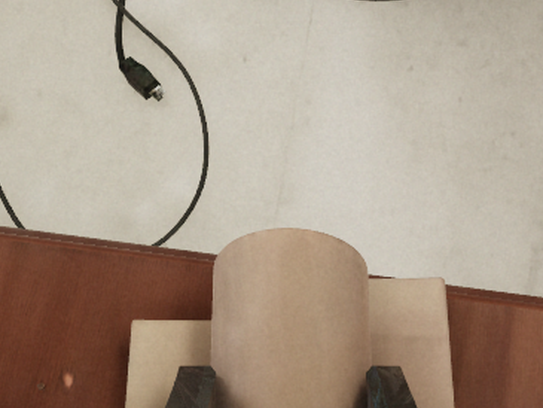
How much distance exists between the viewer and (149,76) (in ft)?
3.73

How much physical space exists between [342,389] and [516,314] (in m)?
0.07

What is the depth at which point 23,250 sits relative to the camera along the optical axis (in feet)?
0.80

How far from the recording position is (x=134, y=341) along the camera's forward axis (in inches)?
8.58

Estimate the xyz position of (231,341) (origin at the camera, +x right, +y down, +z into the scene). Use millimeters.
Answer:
(-7, 26, 190)

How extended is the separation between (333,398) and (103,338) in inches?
2.81

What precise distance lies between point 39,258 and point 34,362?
26mm

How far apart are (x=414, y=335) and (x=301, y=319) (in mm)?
38

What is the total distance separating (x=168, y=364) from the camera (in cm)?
21.6

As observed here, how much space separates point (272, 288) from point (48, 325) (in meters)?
0.07

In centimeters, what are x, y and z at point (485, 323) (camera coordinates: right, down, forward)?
(4.9, 2.8, 23.5)

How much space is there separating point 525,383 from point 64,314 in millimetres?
106

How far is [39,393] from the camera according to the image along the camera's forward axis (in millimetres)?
228

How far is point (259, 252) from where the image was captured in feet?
0.64

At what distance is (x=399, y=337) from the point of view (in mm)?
216

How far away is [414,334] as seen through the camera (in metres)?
0.22

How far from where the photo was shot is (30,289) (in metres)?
0.24

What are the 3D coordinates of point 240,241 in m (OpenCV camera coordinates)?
(-0.006, 0.007, 0.198)
